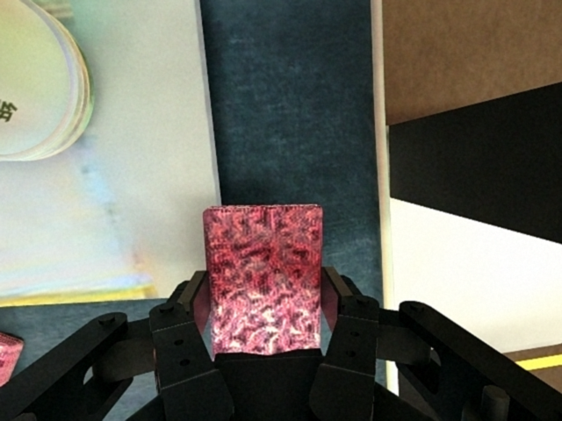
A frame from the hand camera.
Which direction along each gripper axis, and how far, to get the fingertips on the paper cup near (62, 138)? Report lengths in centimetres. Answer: It's 10.1 cm to the left, 7.7 cm up and 1.2 cm forward in the gripper's frame.
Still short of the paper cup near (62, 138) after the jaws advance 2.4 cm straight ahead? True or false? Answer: false
